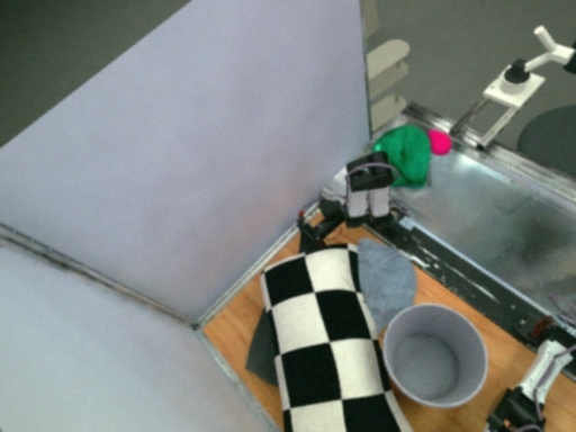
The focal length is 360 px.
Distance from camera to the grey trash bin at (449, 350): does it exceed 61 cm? yep
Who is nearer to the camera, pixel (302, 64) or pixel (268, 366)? pixel (302, 64)
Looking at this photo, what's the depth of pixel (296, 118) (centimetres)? approximately 116.6 cm
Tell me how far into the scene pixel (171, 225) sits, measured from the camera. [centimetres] approximately 105.2 cm
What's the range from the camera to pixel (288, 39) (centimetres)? approximately 96.1 cm
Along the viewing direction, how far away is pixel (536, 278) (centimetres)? approximately 118.0 cm
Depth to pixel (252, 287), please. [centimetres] approximately 140.4 cm
